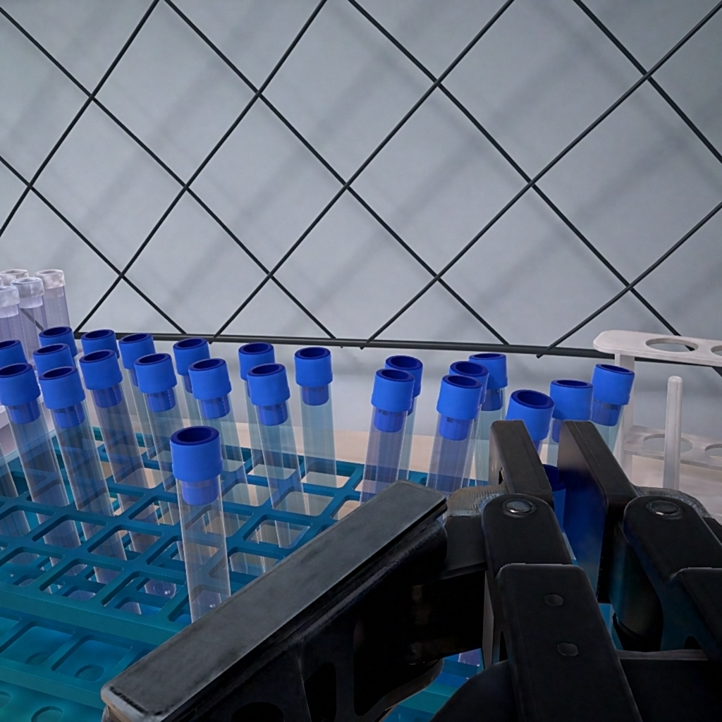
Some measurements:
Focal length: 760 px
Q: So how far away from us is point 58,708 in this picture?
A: It's 262 millimetres away.
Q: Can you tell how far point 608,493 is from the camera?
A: Maybe 133 millimetres.
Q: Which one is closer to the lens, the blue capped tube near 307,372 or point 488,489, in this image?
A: Looks like point 488,489.
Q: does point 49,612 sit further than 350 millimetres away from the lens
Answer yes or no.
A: No
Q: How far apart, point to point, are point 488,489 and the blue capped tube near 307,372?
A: Somewhere around 138 millimetres.
